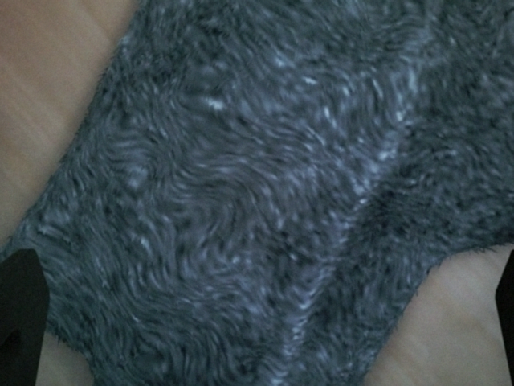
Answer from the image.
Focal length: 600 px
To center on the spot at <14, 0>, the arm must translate left.
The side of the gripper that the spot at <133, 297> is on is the left.
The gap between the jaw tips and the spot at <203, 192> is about 25 mm.
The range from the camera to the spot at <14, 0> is 157 mm.
